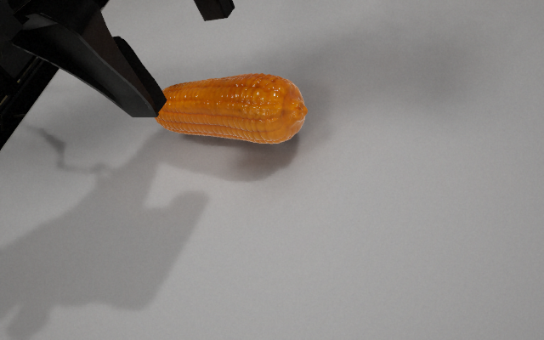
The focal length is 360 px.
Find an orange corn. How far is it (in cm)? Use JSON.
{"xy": [263, 120], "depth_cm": 22.0}
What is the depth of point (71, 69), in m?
0.181
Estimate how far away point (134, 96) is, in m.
0.191
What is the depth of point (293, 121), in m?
0.225
